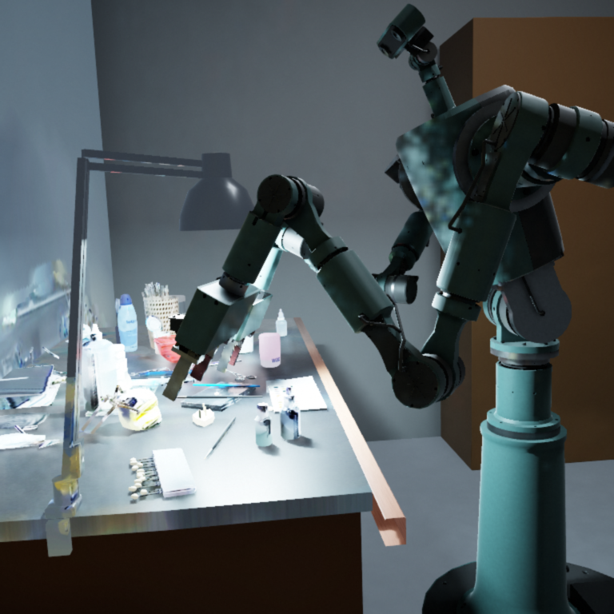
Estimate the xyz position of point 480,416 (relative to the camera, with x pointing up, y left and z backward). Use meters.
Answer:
(-0.455, -0.717, -2.649)

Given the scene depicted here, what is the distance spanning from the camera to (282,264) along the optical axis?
289.3 cm

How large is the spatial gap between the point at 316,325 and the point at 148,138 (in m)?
1.11

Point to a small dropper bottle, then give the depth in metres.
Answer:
(292,416), 0.976 metres

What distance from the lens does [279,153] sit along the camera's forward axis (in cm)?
282.1

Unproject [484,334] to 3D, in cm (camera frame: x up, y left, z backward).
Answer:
(-11.2, -72.3, -260.0)

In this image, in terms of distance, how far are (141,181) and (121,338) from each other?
129.7cm

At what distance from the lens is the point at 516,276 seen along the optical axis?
1.08 meters

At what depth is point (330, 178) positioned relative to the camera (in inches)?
112.63

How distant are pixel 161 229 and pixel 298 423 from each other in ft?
6.57

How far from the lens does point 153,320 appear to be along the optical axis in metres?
1.64

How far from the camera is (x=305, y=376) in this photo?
1.33 metres

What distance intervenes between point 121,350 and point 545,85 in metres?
2.01

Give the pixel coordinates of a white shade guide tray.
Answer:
(179,480)

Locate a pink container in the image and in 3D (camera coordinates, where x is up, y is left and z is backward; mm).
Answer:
(273, 348), at (-92, 76, -1435)

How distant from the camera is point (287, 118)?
2.80m

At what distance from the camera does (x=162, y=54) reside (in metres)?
2.71

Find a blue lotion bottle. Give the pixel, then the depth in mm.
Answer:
(125,304), 1653 mm

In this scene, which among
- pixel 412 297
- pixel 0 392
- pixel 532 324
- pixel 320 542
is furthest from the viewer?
pixel 412 297

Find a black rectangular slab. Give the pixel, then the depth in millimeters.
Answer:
(211, 405), 1141 millimeters

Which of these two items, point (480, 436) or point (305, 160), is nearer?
point (480, 436)

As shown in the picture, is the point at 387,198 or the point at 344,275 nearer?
the point at 344,275

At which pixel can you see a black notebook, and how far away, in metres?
(38, 385), 1.233 metres
